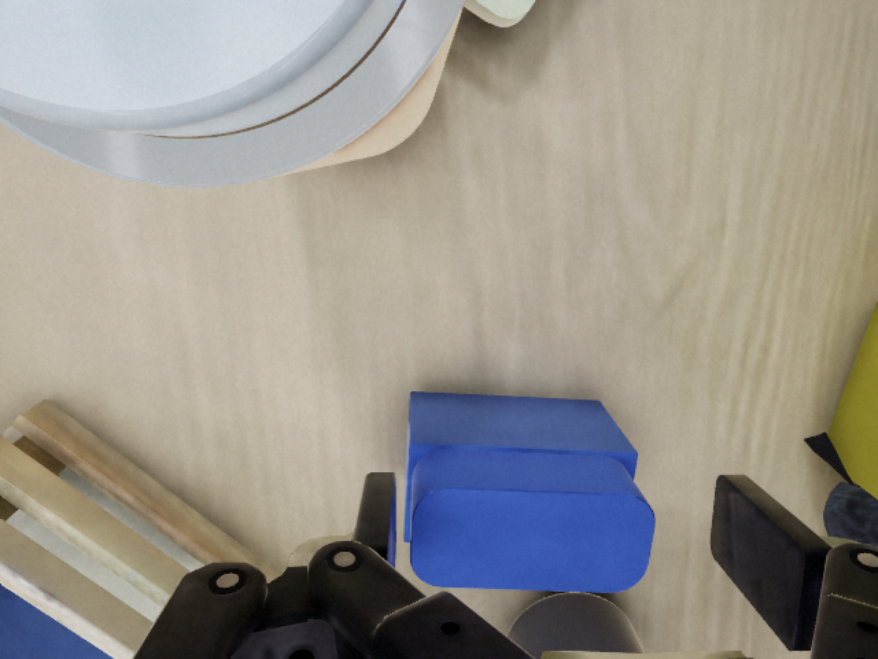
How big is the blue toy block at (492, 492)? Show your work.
Physical size ≈ 6.1 cm
Opposite edges: (404, 488), (646, 499)
Size in the image = √((646 − 404)² + (499 − 488)²) = 242 px
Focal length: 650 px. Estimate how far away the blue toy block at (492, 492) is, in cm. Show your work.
Distance from the camera = focal length × physical size ÷ size in the image = 650 × 6.1 ÷ 242 = 16.4 cm
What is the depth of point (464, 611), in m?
0.089
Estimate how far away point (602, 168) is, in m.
0.192
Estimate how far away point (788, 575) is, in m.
0.126
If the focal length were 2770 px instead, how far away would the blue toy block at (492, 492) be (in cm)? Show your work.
Distance from the camera = focal length × physical size ÷ size in the image = 2770 × 6.1 ÷ 242 = 69.8 cm
